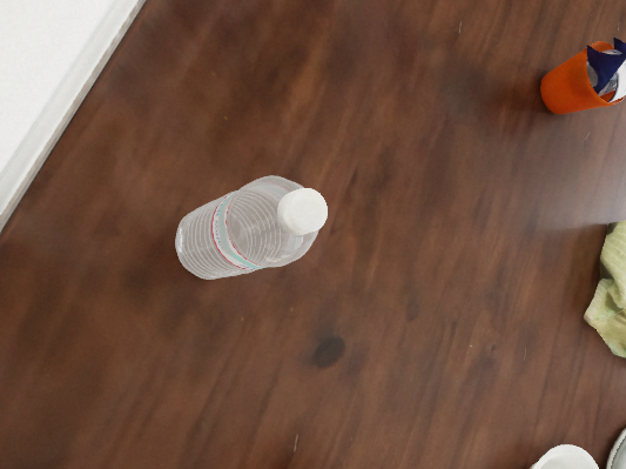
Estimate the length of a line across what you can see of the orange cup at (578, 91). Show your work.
Actual span: about 6.6 cm
Opposite edges: (560, 64), (590, 109)
Apparent span = sqrt((590 - 560)^2 + (109 - 64)^2) = 54 px
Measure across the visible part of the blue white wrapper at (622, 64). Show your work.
Actual span: about 6.6 cm
Opposite edges: (622, 42), (622, 96)
Apparent span = 96 - 42 = 54 px
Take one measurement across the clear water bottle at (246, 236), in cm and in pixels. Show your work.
Actual span: about 6.0 cm
Opposite edges: (230, 192), (258, 269)
Apparent span = sqrt((258 - 230)^2 + (269 - 192)^2) = 82 px
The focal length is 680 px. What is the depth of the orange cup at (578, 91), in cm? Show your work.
Distance = focal length * actual span / apparent span = 680 * 6.6 / 54 = 83.1 cm
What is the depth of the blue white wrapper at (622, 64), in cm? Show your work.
Distance = focal length * actual span / apparent span = 680 * 6.6 / 54 = 83.1 cm
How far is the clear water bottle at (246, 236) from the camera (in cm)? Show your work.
Distance = focal length * actual span / apparent span = 680 * 6.0 / 82 = 49.8 cm
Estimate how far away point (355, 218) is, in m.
0.693
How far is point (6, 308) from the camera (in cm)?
51.4
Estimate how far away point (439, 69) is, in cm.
78.1
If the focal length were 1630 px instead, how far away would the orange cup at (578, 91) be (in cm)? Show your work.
Distance = focal length * actual span / apparent span = 1630 * 6.6 / 54 = 199.2 cm
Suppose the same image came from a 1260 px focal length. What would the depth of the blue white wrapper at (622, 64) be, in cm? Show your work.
Distance = focal length * actual span / apparent span = 1260 * 6.6 / 54 = 154.0 cm
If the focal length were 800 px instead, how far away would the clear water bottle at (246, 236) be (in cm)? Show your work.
Distance = focal length * actual span / apparent span = 800 * 6.0 / 82 = 58.5 cm
